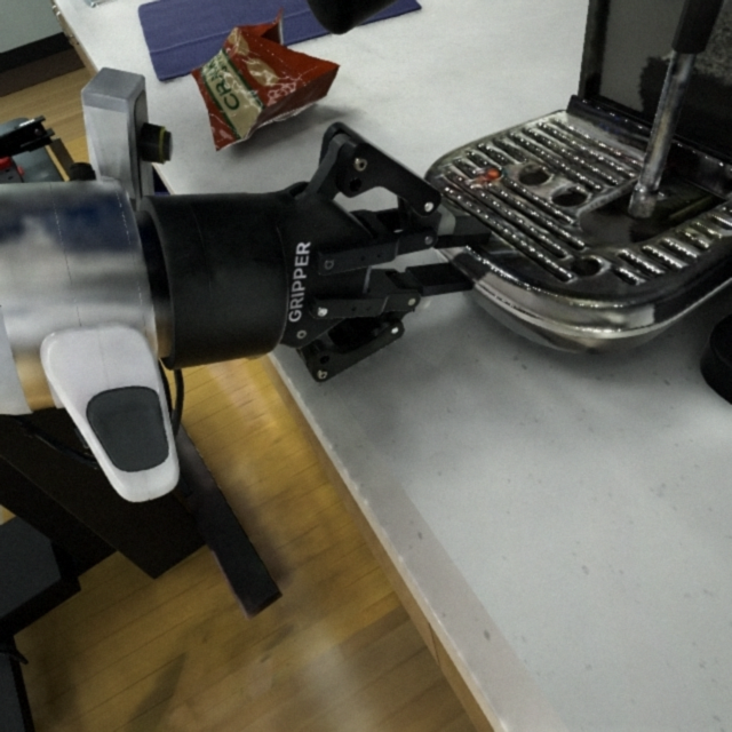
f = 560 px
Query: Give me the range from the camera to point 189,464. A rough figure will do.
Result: Roughly 49 inches.
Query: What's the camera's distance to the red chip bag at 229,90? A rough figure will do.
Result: Its depth is about 21 inches.
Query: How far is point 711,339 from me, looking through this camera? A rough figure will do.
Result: I'd estimate 11 inches.
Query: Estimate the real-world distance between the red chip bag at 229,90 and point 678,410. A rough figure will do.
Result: Somewhere around 19 inches.
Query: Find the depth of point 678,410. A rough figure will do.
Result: Depth: 11 inches.
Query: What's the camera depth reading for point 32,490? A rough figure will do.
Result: The camera is 37 inches from point 32,490.
